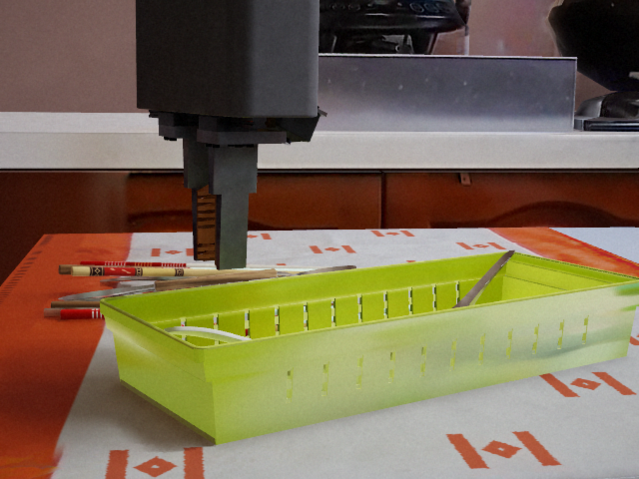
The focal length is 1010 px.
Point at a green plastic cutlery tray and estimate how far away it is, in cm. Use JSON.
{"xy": [536, 331], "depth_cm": 55.4}
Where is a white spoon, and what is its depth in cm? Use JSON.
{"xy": [193, 332], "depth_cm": 51.6}
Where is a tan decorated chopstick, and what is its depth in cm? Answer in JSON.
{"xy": [115, 271], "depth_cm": 72.6}
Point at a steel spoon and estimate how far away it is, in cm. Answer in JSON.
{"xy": [492, 271], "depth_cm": 64.2}
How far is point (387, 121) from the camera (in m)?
1.189
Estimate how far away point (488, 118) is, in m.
1.205
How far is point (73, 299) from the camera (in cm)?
70.5
